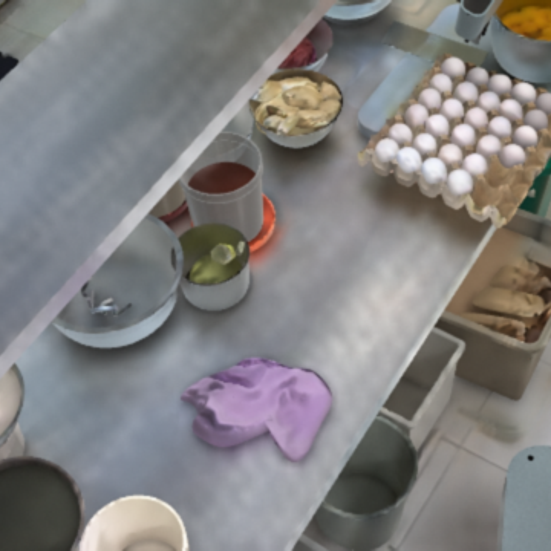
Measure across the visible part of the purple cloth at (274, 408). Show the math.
Actual size ≈ 22.3 cm
Edges: (184, 390), (324, 419)
Size in pixels = √((324 - 184)² + (419 - 390)²) = 143 px
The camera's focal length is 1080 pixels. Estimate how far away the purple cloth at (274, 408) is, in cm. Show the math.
Distance = focal length · actual size / size in pixels = 1080 · 22.3 / 143 = 168.4 cm
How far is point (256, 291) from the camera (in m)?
1.81
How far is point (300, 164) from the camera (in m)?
1.97
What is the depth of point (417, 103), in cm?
196.0
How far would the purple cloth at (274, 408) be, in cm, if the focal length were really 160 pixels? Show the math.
Distance = focal length · actual size / size in pixels = 160 · 22.3 / 143 = 25.0 cm
